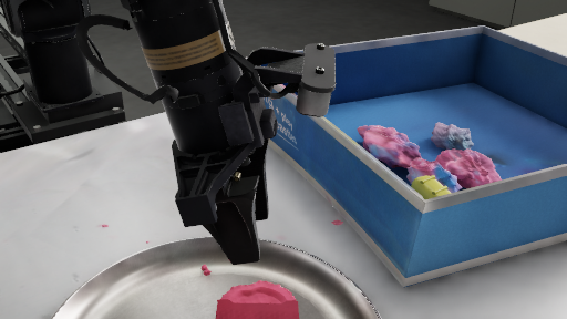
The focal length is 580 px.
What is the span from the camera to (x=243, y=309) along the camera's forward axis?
459mm

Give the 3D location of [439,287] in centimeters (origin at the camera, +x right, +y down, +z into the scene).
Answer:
(13.7, 11.3, 50.9)

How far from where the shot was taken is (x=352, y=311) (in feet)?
1.552

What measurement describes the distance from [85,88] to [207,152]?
1.490 ft

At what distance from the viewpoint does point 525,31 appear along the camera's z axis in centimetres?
120.6

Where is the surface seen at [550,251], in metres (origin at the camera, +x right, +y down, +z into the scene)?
(0.257, 0.089, 0.555)

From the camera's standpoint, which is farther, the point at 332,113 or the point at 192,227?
the point at 332,113

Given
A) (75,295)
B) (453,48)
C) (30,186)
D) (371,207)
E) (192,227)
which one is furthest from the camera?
(453,48)

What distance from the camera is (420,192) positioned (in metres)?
0.573

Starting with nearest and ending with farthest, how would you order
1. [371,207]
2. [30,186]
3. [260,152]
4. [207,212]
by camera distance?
[207,212] < [260,152] < [371,207] < [30,186]

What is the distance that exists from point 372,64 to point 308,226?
1.130ft

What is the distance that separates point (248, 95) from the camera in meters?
0.363

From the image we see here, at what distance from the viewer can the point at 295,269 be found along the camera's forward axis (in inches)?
20.46

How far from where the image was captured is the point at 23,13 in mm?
691

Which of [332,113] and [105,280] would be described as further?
[332,113]

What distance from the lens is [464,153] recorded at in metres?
0.659

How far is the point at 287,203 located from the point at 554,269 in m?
0.268

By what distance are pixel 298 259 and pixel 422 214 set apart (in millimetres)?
124

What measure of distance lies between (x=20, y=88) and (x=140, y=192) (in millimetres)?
348

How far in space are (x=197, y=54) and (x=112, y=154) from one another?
16.02 inches

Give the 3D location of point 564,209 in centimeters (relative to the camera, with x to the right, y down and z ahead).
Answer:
(26.4, 4.7, 54.3)

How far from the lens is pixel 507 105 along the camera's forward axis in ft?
2.799

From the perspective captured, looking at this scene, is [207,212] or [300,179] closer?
[207,212]
